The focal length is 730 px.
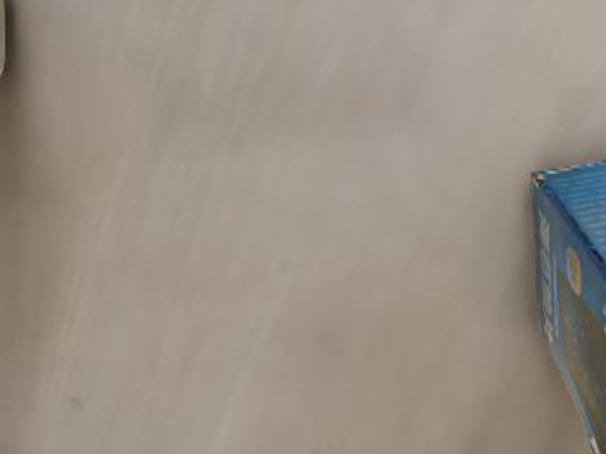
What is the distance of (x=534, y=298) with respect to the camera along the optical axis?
329 millimetres

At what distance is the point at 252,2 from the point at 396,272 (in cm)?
13.1

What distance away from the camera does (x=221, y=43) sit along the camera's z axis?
0.278 metres

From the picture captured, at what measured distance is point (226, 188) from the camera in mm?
308

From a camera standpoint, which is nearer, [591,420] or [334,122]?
[591,420]

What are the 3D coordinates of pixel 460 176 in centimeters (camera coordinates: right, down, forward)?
(6.6, -2.1, 30.0)

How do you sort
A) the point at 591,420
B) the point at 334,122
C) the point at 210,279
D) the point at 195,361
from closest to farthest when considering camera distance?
the point at 591,420 < the point at 334,122 < the point at 210,279 < the point at 195,361

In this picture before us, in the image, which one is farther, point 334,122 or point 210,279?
point 210,279

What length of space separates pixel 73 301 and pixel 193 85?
121 millimetres

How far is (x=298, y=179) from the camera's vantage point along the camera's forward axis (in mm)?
304

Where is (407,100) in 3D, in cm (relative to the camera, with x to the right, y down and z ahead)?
(4.1, -5.0, 28.5)

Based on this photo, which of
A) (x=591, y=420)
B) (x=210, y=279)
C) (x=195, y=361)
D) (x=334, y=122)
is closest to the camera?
(x=591, y=420)

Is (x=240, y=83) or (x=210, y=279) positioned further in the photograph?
(x=210, y=279)

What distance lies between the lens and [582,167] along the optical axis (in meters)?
0.289

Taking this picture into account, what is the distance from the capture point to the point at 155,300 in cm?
33.8

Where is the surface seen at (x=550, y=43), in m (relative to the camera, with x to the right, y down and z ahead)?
(0.094, -0.069, 0.271)

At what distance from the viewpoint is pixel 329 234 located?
31.7 centimetres

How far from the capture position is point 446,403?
36.2 centimetres

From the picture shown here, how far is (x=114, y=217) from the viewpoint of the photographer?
12.51 inches

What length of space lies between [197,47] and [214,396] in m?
0.175

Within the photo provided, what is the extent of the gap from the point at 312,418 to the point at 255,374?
1.58 inches

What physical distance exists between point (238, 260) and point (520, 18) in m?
0.155

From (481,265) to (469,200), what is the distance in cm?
3.4
